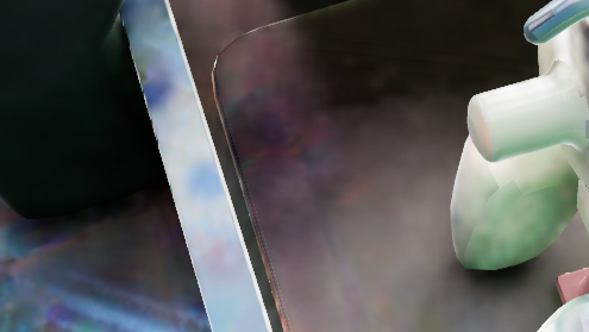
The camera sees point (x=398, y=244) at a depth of 22.0 centimetres.
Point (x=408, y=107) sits 23.3 centimetres from the camera.
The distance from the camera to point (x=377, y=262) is 21.9 centimetres.
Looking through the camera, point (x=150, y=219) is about 22.5 centimetres away.
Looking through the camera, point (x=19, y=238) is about 22.5 centimetres away.
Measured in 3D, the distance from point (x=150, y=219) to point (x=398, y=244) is 6.0 centimetres.
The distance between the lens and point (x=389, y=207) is 22.4 centimetres.
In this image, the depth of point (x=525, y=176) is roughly 15.9 centimetres.
